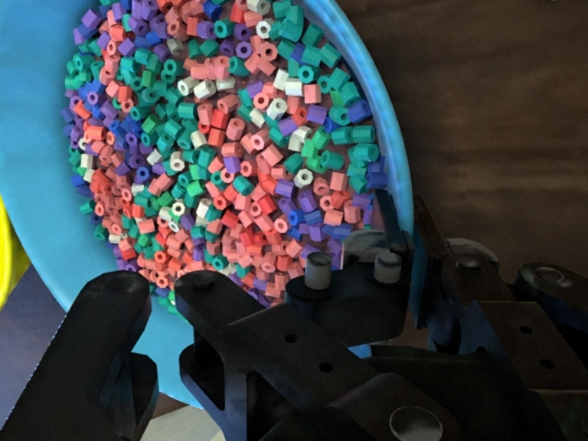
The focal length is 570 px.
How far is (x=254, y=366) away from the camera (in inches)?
3.81

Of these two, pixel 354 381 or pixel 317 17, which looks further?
pixel 317 17

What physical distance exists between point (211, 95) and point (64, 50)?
0.071 meters

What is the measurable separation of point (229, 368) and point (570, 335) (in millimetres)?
75

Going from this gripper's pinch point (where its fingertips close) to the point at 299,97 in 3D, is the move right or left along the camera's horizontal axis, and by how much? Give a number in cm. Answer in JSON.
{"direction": "left", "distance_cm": 2.8}

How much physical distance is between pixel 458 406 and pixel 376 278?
4.5 centimetres

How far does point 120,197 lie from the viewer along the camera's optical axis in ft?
0.761

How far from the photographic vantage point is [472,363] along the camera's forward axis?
102mm

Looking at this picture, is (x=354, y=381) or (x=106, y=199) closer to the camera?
(x=354, y=381)

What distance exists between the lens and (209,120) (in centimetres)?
19.2

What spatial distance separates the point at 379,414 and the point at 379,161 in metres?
0.106

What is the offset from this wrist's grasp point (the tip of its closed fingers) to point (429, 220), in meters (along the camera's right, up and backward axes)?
(0.007, 0.002, 0.020)

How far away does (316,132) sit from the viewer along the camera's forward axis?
0.177m

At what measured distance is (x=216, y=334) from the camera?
106mm

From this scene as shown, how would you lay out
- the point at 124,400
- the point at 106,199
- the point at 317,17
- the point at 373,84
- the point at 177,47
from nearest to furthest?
the point at 124,400 < the point at 373,84 < the point at 317,17 < the point at 177,47 < the point at 106,199

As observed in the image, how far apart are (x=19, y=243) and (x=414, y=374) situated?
21.5 centimetres

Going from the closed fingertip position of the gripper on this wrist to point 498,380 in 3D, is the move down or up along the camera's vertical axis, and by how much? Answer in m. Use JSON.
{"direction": "down", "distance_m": 0.026}

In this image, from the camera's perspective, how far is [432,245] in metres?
0.142

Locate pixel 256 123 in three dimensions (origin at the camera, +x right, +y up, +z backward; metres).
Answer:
(-0.012, 0.032, -0.188)

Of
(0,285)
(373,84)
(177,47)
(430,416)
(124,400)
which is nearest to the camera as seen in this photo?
(430,416)

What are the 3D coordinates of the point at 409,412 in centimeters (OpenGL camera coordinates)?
(1.6, -2.7, -7.9)

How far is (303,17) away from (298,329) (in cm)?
10.6

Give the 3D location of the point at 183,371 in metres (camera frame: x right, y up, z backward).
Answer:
(-0.024, -0.033, -0.125)

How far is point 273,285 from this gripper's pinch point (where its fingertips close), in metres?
0.055

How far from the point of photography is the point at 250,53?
0.178 meters

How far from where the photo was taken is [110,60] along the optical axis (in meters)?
0.205

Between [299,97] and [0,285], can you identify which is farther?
[0,285]
